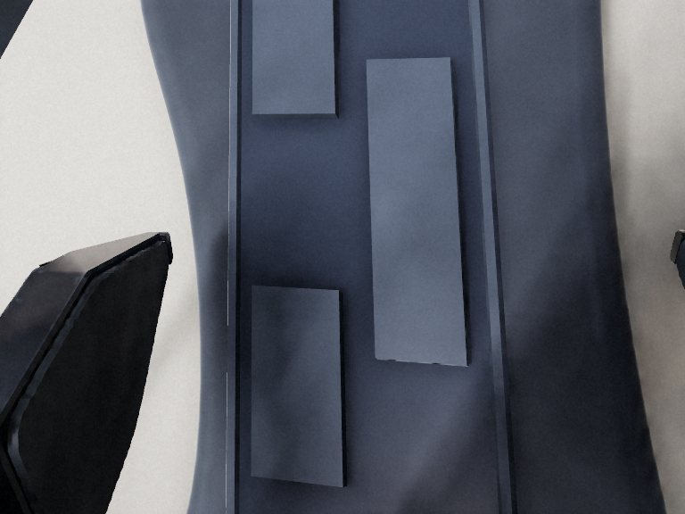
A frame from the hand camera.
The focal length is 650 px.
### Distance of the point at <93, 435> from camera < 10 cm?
Yes

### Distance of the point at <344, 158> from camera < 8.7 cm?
No

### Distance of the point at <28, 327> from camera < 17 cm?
Yes

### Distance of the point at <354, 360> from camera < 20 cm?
Yes

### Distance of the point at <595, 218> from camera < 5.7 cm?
No

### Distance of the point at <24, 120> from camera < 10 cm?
No

